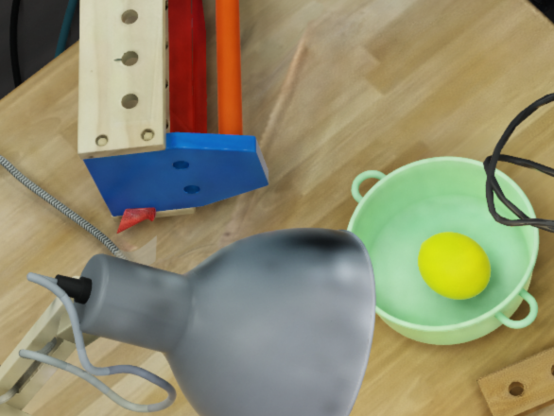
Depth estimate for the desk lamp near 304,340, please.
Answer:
around 4.7 ft
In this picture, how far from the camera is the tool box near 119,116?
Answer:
around 6.3 ft
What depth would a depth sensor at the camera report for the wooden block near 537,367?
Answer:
around 6.2 ft
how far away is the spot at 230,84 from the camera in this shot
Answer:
around 6.5 ft
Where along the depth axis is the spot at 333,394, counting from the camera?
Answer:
around 4.7 ft
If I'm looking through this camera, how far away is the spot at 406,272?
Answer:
around 6.4 ft
